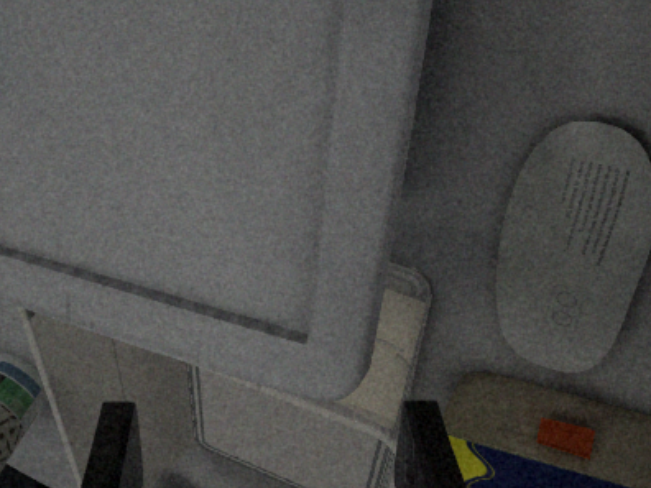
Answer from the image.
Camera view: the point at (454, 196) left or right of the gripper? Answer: right
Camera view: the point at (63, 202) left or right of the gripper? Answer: left
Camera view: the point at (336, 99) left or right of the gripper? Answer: right
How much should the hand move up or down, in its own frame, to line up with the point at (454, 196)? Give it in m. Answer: 0.025 m down
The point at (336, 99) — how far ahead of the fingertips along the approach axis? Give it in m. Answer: 0.109 m
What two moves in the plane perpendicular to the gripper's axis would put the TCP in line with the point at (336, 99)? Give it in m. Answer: 0.024 m right / 0.043 m up
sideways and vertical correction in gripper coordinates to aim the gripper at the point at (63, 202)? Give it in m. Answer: 0.082 m left / 0.014 m down
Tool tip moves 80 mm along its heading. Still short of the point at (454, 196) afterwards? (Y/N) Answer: Y
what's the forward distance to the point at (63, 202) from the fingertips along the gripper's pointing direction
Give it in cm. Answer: 16.3 cm
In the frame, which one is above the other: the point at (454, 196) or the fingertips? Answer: the point at (454, 196)
